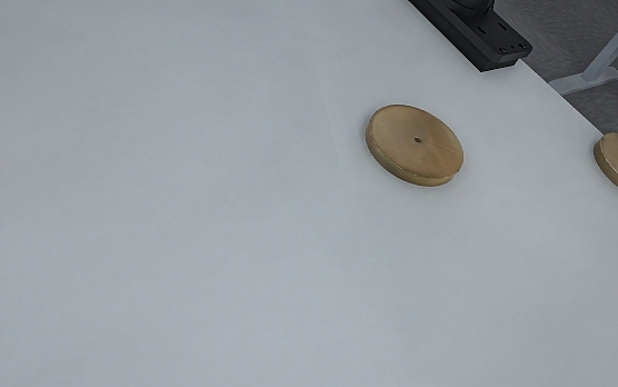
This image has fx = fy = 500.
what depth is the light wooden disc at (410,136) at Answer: 447 millimeters
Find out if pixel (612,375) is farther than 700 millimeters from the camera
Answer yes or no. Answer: no
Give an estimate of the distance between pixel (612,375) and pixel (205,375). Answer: 292 millimeters
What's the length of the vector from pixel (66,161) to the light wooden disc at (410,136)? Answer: 278 millimeters
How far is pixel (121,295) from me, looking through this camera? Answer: 293 millimeters
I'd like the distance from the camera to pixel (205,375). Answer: 277 millimeters
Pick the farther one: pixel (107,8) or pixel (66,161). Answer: pixel (107,8)
